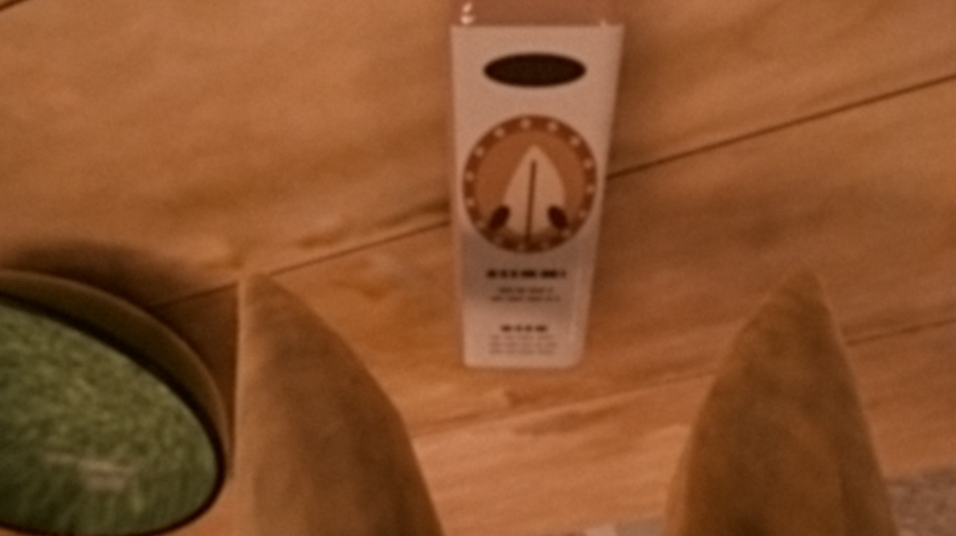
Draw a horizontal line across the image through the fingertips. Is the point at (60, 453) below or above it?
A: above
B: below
B
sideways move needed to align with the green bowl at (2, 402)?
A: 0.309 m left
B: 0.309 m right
A
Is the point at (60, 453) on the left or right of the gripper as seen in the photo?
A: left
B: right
A
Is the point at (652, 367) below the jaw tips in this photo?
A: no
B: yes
B
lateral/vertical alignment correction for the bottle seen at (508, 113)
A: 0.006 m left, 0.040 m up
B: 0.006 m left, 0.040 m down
A
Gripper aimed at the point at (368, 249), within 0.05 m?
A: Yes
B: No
B
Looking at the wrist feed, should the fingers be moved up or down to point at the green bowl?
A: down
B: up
A
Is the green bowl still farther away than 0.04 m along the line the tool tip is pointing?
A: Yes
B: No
A
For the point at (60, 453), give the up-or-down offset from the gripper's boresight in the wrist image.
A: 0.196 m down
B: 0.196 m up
A
